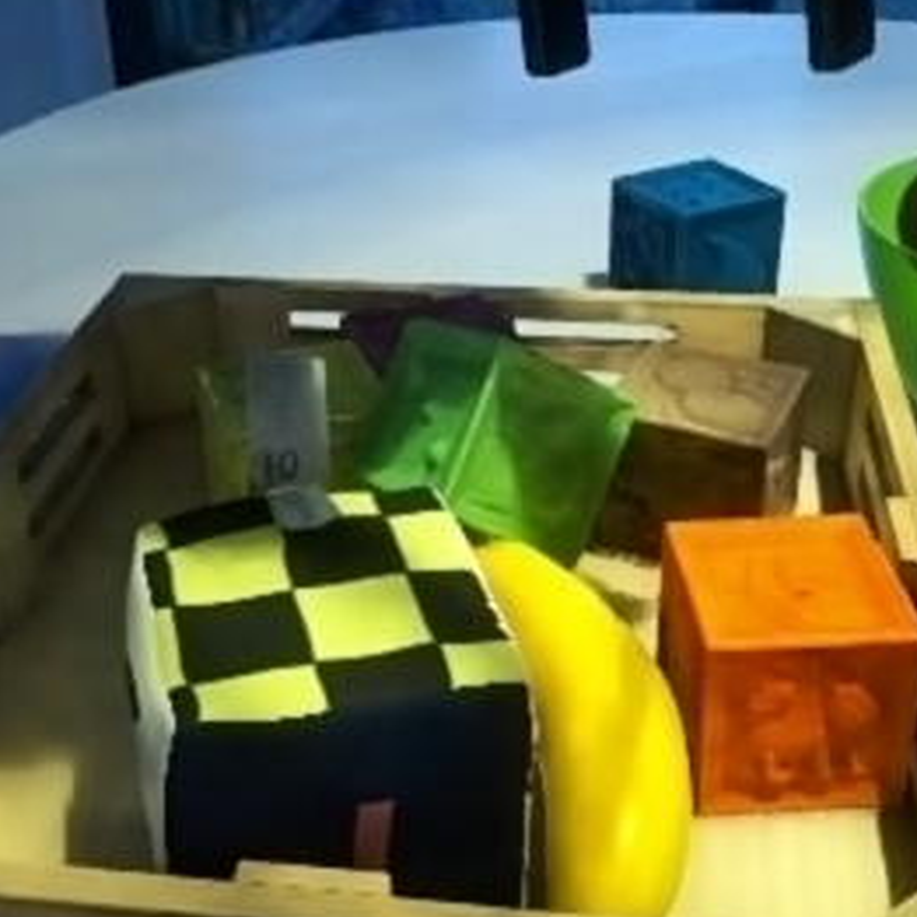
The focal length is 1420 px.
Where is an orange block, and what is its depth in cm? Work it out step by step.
Position in the image: (792, 698)
Edges: (786, 518), (800, 811)
Apparent size = sqrt((800 - 786)**2 + (811 - 518)**2) = 293 px
Real size ~ 7.4 cm
Depth = focal length * real size / apparent size = 1420 * 7.4 / 293 = 35.9 cm
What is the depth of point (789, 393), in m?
0.44
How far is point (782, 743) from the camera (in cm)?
34.4
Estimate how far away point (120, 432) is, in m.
0.53
